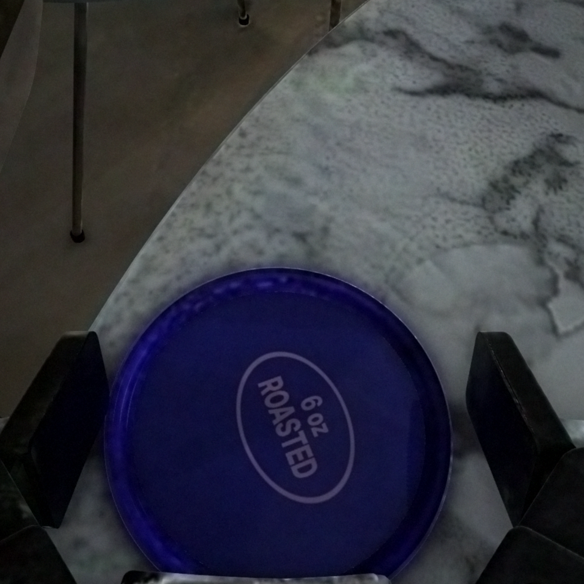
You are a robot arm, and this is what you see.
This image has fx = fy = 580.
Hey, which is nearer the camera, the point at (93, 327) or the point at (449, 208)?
The point at (93, 327) is closest.
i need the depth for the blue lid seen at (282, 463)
That's 14.3 cm.
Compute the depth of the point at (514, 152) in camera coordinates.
About 20.1 cm from the camera.
